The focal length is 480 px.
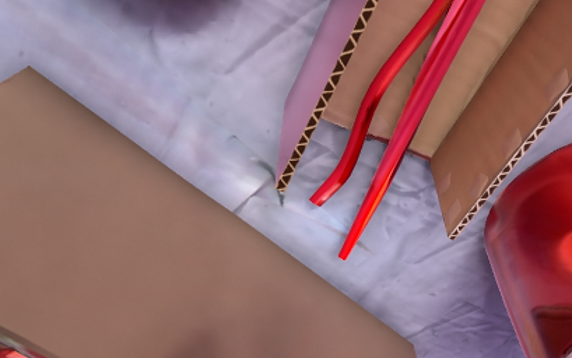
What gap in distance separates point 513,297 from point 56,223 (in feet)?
0.75

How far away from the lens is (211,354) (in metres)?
0.21

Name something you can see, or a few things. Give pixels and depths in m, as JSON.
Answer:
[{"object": "long red stick", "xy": [442, 51], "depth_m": 0.220}]

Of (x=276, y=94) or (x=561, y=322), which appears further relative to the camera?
(x=276, y=94)

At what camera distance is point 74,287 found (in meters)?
0.18

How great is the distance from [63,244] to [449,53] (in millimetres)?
185

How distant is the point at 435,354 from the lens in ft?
1.23

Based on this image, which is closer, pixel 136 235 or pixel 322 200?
pixel 136 235

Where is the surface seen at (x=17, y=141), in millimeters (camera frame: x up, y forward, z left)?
(15, 214, 114)

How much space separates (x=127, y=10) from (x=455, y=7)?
0.15m

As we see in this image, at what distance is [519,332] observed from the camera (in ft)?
0.81

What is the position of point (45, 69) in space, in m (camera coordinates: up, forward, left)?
(0.055, 0.253, 0.120)

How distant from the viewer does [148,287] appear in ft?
0.69

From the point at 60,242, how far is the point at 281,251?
0.490 ft

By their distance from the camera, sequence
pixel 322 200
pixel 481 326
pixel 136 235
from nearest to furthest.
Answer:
pixel 136 235, pixel 322 200, pixel 481 326

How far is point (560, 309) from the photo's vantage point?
8.49 inches

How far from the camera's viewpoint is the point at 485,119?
0.730 feet

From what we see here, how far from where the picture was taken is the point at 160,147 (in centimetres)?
27.5
